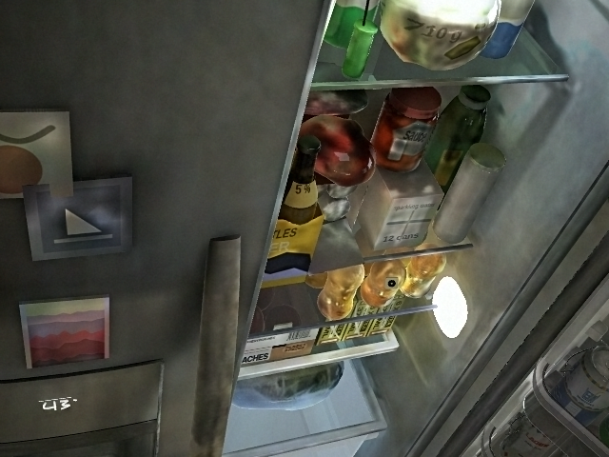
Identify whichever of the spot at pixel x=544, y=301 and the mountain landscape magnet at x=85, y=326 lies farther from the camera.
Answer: spot at pixel x=544, y=301
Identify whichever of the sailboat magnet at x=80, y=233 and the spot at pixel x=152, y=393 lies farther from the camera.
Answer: spot at pixel x=152, y=393
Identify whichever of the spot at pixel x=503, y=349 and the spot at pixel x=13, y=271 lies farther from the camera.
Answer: spot at pixel x=503, y=349
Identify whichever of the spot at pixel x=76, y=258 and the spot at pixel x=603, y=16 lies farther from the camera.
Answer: spot at pixel x=603, y=16
